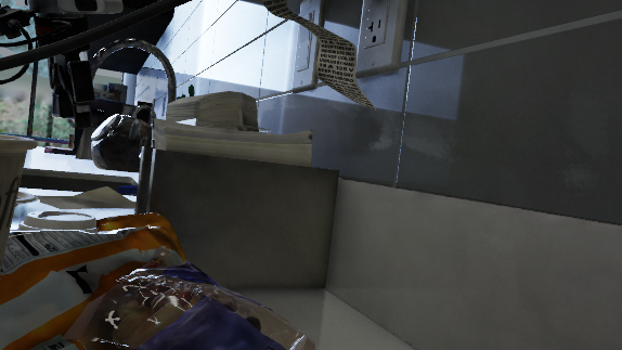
<question>What distance is the surface at <121, 169> from the camera at?
1. 174.6 cm 2. 99.8 cm</question>
<answer>1.</answer>
<question>What distance is the surface at <506, 232> from the camera at?
1. 45.5 cm 2. 15.3 cm 3. 8.9 cm 4. 26.4 cm</question>
<answer>4.</answer>
<question>What distance is the surface at <47, 277> from the camera at?
1. 12.9 cm 2. 21.9 cm 3. 7.6 cm</question>
<answer>2.</answer>
<question>What distance is the surface at <135, 189> from the camera at?
1. 109.9 cm 2. 218.8 cm</question>
<answer>1.</answer>
<question>What distance is the surface at <315, 155> from the camera at?
1. 35.6 cm 2. 54.5 cm 3. 83.3 cm</question>
<answer>2.</answer>
<question>What distance is the surface at <185, 8> from the camera at?
1. 50.5 cm 2. 73.8 cm 3. 158.0 cm 4. 108.0 cm</question>
<answer>3.</answer>
<question>Less than 82 cm from the camera: is that where the surface at <415, 292> is?
1. Yes 2. No</question>
<answer>1.</answer>
